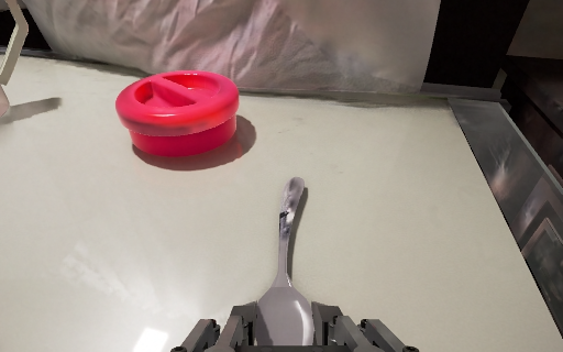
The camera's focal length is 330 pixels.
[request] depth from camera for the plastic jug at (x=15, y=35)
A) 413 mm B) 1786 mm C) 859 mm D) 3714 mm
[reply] A
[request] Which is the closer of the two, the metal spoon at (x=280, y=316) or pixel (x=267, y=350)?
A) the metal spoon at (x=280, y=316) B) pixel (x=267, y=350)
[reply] B
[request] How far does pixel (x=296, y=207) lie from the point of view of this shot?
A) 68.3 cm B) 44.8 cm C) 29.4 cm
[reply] C
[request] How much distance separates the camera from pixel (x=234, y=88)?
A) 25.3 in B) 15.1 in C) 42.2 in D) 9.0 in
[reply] B
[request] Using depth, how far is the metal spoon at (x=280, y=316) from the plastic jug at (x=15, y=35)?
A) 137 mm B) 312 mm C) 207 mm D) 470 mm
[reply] D
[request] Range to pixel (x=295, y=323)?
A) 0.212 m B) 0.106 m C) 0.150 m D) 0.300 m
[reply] A
